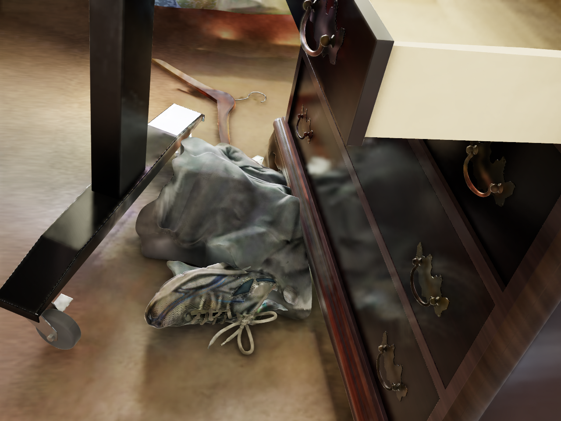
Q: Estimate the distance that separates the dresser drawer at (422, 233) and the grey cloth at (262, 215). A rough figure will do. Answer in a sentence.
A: The straight-line distance between the dresser drawer at (422, 233) and the grey cloth at (262, 215) is 17 in.
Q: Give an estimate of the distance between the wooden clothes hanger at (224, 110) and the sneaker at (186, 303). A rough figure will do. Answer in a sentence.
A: The 3D distance between the wooden clothes hanger at (224, 110) and the sneaker at (186, 303) comes to 27 in.
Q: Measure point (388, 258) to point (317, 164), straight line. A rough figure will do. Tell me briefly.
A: As the crow flies, point (388, 258) to point (317, 164) is 15 in.
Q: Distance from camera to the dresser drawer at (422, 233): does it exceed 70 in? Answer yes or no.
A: no
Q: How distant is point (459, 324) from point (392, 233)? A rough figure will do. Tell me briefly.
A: The straight-line distance between point (392, 233) and point (459, 324) is 8 in.
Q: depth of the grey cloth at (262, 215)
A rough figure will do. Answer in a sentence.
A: The grey cloth at (262, 215) lies at roughly 47 in from the camera.
